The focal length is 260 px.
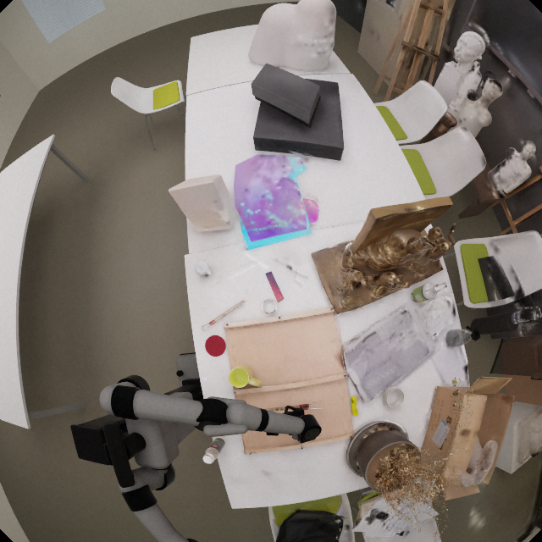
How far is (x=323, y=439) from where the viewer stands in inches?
34.42

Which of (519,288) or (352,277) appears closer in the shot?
(352,277)

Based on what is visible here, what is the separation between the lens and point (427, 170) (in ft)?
4.852

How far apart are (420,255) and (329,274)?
1.232 ft

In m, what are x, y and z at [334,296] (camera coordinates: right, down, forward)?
(0.258, 0.104, 1.015)

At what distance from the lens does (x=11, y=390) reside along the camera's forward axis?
0.965 meters

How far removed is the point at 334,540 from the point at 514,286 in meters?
1.891

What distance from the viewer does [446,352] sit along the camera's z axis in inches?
36.93

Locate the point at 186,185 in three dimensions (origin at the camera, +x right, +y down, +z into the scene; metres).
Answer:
(-0.296, -0.302, 0.839)

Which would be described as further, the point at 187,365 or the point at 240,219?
the point at 187,365

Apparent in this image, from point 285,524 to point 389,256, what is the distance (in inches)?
58.39

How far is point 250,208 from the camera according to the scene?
1.140 m

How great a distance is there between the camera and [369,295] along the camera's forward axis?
100.7 cm

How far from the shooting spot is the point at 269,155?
1203 mm

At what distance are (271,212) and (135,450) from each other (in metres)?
1.031

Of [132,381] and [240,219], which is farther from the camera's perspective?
[240,219]

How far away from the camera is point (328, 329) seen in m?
1.004
